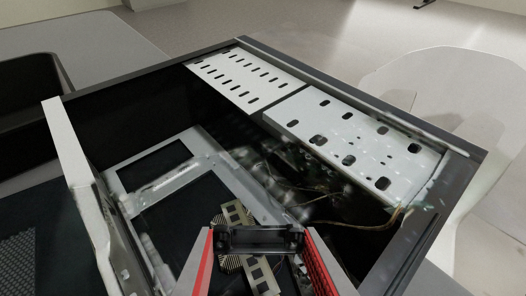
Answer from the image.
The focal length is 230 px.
L/R offset to the ram stick located at (258, 279) from the tips? (Unit: millimeters) Just the number. Count left as positive. Answer: -9
How far ahead along the tool axis is the ram stick located at (258, 279) from the TCP? (Unit: millimeters) Just the number. Answer: 104
how far up or down should you move the gripper, in its own frame, to line up on the ram stick located at (258, 279)? (Unit: millimeters) Just the number. Use signs: + is down. Answer: +124
